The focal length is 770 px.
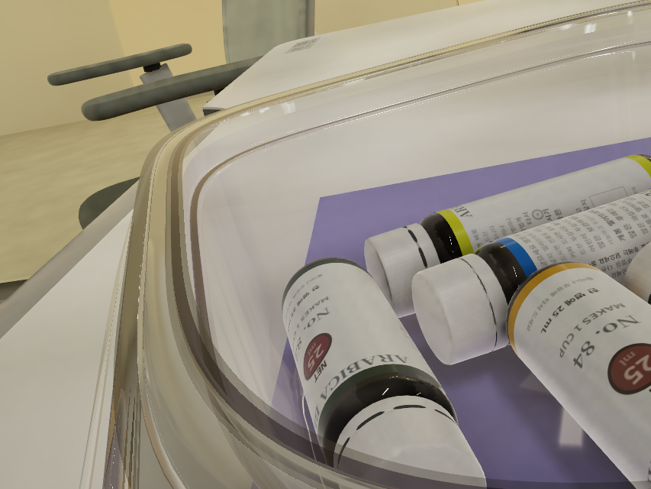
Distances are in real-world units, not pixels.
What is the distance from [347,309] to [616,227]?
61 mm

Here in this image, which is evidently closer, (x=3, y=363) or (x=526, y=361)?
(x=526, y=361)

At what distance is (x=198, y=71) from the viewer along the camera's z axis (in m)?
1.167

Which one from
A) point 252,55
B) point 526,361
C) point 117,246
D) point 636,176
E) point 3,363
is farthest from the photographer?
point 252,55

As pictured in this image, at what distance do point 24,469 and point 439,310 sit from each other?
0.332ft

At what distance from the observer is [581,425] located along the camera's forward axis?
0.418 ft

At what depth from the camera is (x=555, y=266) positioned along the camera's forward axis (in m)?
0.148

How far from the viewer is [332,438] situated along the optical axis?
0.124 meters

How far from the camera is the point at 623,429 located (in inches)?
4.40

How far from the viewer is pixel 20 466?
6.94 inches

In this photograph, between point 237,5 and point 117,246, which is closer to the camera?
point 117,246

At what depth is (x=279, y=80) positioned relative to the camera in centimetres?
63.4

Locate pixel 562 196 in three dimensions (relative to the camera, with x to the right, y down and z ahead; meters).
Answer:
(0.058, -0.012, 0.186)

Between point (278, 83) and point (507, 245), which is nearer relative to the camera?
point (507, 245)

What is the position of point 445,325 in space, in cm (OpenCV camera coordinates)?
(2.4, 1.6, 15.6)

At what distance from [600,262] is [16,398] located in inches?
6.05

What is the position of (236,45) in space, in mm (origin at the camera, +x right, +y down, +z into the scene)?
(-192, -429, 1655)

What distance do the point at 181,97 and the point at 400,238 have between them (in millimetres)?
961

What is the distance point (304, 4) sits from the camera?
1.272m

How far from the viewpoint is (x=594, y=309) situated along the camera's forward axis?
5.15 inches

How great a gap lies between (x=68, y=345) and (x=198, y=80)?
2.987ft

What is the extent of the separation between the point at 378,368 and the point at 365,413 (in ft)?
0.033

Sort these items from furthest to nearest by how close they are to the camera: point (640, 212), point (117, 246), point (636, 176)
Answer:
point (117, 246) → point (636, 176) → point (640, 212)
